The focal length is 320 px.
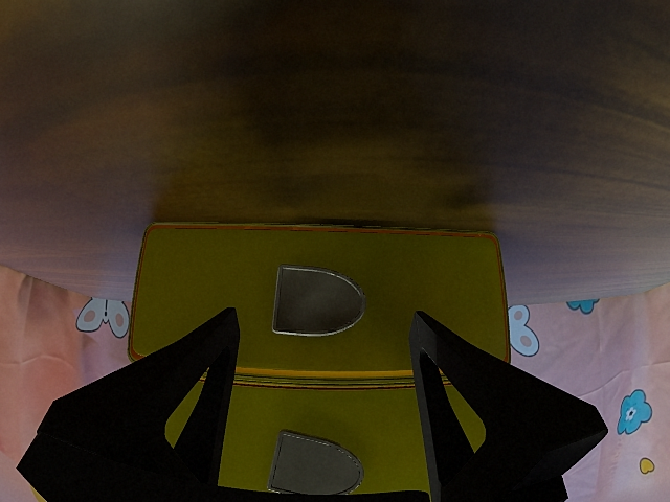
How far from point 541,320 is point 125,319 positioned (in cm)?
66.8

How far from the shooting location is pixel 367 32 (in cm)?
5.6

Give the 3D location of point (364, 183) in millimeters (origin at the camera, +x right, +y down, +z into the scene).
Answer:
(11, -25, 117)

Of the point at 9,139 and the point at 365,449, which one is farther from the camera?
the point at 365,449

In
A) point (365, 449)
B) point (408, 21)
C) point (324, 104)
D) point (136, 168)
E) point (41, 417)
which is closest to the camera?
point (408, 21)

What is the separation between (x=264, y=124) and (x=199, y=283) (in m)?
0.087

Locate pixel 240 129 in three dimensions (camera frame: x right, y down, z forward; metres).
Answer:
(-0.028, -0.036, 0.087)

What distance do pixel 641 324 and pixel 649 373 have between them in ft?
0.316

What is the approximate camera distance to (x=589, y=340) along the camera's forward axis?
0.397m

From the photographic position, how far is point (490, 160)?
98 millimetres

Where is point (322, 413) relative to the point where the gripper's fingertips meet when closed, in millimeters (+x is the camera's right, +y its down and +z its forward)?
(-2, 44, 10)

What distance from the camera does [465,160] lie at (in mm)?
100

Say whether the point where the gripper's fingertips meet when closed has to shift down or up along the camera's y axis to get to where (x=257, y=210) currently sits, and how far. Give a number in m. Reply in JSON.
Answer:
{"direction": "up", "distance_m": 0.045}

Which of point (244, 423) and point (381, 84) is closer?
point (381, 84)

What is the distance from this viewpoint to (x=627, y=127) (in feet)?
0.224

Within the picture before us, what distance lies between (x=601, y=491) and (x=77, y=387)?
94.1 centimetres

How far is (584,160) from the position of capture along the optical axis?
0.090 metres

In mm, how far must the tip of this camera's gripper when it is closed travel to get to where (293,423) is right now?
51

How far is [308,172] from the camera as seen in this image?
110 millimetres

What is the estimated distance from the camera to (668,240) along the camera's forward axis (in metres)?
0.156

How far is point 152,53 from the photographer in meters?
0.057

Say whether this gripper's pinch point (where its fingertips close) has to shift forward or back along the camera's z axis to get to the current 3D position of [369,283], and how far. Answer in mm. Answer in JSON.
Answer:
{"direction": "forward", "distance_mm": 29}

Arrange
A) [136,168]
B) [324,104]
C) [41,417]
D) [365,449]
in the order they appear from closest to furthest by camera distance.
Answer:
[324,104]
[136,168]
[365,449]
[41,417]

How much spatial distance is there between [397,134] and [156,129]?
0.240 feet

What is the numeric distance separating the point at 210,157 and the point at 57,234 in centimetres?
16.7

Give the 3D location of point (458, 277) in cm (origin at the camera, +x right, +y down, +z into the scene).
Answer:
(6.0, 1.3, 14.9)

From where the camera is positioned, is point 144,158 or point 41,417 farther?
point 41,417
